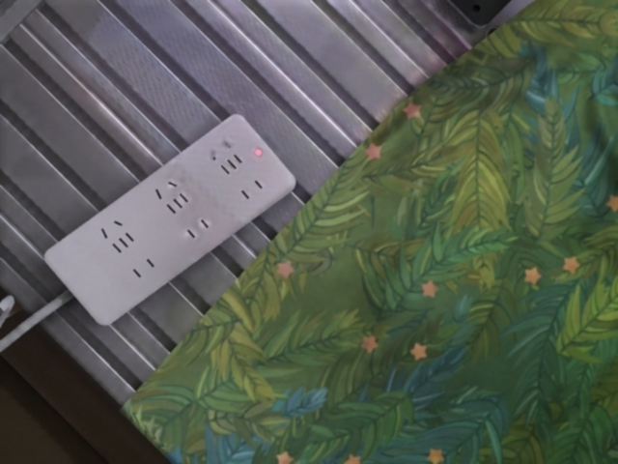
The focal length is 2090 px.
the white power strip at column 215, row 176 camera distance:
1.63 metres
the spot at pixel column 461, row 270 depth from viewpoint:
1.66 metres
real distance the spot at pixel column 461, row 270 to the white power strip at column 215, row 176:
0.21 metres
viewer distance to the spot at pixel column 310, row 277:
1.66 metres
